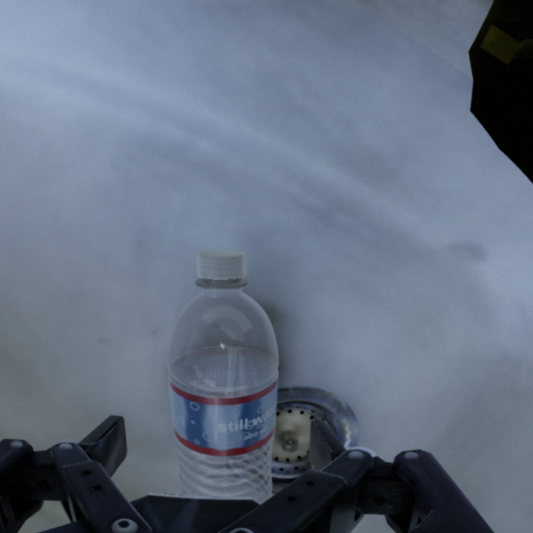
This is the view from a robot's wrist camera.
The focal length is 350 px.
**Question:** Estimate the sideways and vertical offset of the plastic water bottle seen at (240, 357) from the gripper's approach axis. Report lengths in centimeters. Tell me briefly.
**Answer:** The gripper should go 1.1 centimeters right and 3.5 centimeters up.

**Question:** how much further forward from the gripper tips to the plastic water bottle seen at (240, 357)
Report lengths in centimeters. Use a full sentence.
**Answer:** Moving straight along its axis, the tool tip reaches the level of the plastic water bottle seen at (240, 357) after 1.1 centimeters.

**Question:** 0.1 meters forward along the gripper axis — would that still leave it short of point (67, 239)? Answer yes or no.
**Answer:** no

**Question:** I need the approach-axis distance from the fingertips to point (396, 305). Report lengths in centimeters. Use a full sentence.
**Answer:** In the pointing direction, the distance still to close between the jaws and point (396, 305) is 6.9 centimeters.

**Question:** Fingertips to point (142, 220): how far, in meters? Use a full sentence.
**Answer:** The Euclidean distance from the gripper fingertips to point (142, 220) is 0.139 meters.

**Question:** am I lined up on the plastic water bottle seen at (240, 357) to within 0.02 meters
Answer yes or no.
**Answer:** no

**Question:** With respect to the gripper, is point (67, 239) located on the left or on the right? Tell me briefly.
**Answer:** Point (67, 239) is positioned to the gripper's left.

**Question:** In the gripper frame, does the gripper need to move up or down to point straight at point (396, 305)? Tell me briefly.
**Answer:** The gripper should go up.

